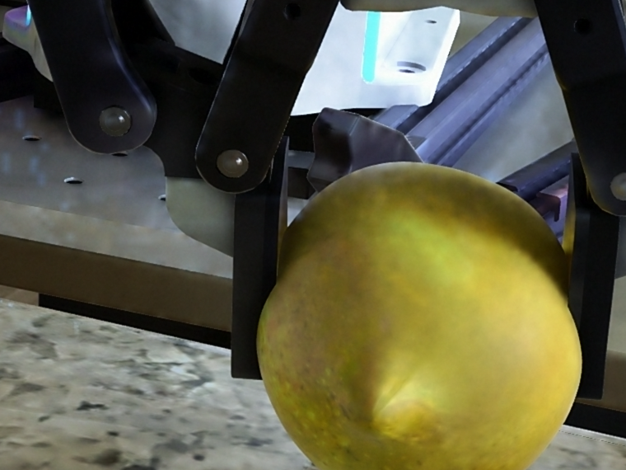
depth of the yellow lemon at (x=359, y=371) (millimetres) = 299
less depth (the surface at (x=510, y=354) vs the surface at (x=544, y=54)) = surface at (x=510, y=354)
depth reading for the surface at (x=224, y=102) (millimetres) = 300
true distance the yellow lemon at (x=359, y=371) to the surface at (x=275, y=145) (millimetres) = 38
the surface at (x=478, y=251) z distance from camera (millimetres) = 308
range to the surface at (x=511, y=22) (millimetres) = 901
depth reading for the surface at (x=275, y=145) (millimetres) = 303
